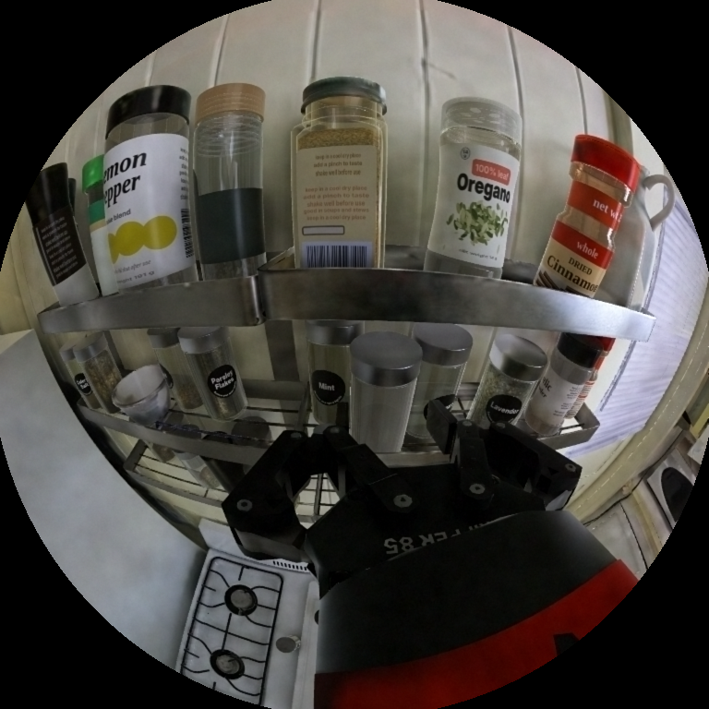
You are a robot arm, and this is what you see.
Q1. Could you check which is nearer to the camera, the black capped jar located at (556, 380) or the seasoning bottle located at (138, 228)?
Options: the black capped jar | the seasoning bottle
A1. the seasoning bottle

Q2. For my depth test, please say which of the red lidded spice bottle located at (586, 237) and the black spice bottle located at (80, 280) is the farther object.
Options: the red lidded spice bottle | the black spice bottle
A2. the black spice bottle

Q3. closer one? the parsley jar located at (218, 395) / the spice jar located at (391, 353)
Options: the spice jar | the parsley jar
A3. the spice jar

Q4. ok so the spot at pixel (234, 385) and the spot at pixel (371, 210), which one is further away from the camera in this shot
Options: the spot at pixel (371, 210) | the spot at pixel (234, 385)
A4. the spot at pixel (234, 385)

